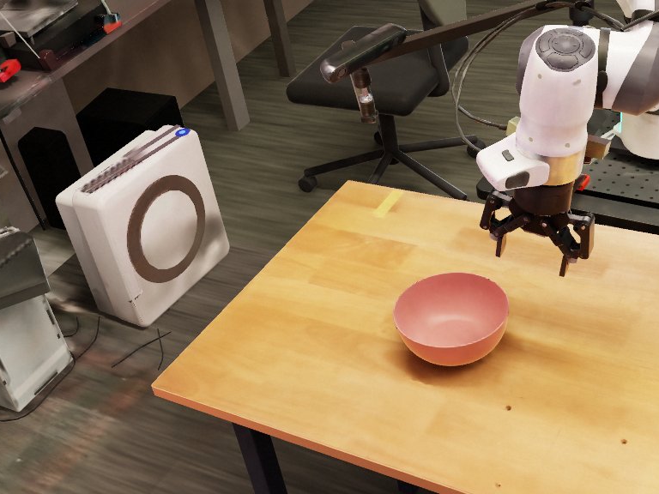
Distance of point column 54, row 432 relative to the pink bowl at column 434, row 311? Reply in plain English.
=> Estimated: 1.41 m.
Tell me whether point column 54, row 432 is closer to the camera than the pink bowl at column 434, row 311. True or false?
=> false
Tell me the distance from the camera to point column 621, row 388. Reply in plain English.
=> It's roughly 1.35 m from the lens.
